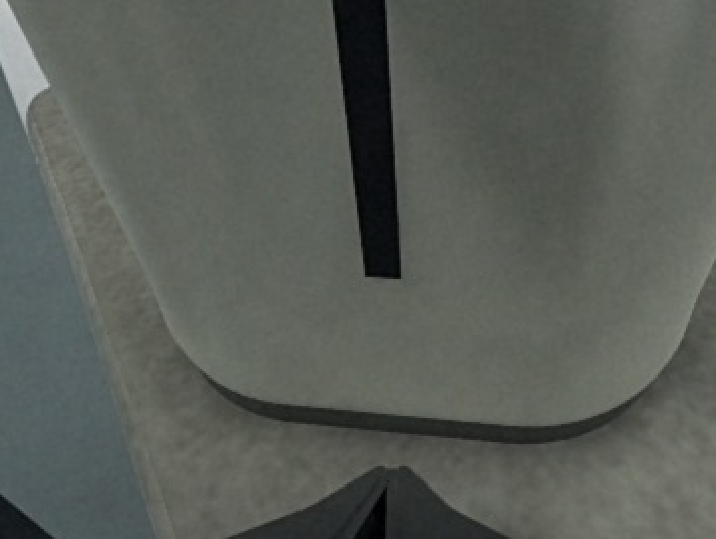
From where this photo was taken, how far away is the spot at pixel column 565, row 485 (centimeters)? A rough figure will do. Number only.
13

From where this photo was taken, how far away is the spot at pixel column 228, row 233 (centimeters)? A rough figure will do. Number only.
10

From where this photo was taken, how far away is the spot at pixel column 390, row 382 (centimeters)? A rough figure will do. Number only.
12

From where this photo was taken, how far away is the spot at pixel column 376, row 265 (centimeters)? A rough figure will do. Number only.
10

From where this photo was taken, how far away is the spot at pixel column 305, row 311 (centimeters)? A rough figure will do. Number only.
11

